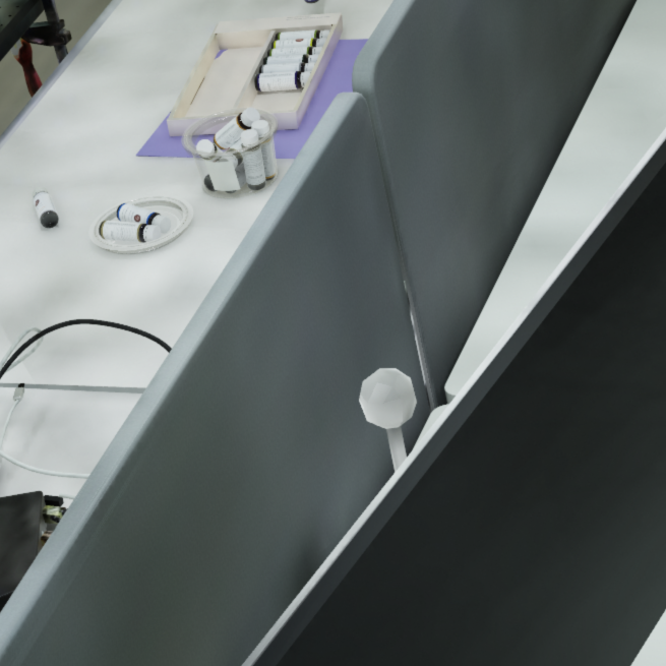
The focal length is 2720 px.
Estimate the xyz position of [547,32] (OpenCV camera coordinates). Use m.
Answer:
(0.263, -0.369, 3.339)

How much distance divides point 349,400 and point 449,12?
508mm

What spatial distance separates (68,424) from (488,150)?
574 mm

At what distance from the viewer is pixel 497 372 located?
1889 mm

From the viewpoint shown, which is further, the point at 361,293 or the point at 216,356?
the point at 361,293

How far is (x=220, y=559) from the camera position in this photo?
244.2 centimetres

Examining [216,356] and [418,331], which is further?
[418,331]

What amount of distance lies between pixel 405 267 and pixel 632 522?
0.809m

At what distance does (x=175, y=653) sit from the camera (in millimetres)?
2356

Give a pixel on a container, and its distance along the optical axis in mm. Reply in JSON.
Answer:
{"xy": [259, 156], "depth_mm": 3416}

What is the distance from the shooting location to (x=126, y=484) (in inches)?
88.89

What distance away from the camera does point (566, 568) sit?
202.7 cm

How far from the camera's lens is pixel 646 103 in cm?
345.1

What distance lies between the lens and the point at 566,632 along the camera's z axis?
204.1cm

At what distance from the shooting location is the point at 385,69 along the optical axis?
9.227ft

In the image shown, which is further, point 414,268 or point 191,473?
point 414,268

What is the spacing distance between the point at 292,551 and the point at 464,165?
2.069 feet

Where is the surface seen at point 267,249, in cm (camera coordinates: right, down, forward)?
(-6.0, -7.7, 252.8)
